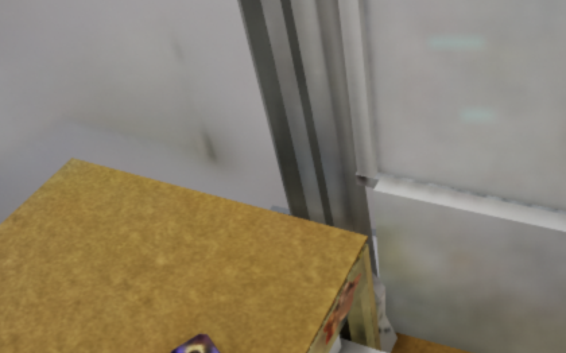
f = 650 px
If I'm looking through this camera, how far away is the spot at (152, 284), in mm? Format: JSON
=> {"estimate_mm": 633}
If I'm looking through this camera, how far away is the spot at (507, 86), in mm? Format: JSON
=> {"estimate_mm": 525}
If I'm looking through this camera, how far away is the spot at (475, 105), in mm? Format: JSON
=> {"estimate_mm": 551}
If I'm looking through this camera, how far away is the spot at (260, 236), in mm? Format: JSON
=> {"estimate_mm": 656}
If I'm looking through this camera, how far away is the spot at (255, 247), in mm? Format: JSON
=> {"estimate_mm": 646}
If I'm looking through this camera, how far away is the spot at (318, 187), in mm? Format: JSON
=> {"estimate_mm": 670}
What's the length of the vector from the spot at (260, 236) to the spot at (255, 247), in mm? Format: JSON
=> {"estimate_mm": 15}
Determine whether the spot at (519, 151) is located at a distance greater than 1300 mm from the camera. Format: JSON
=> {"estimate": false}
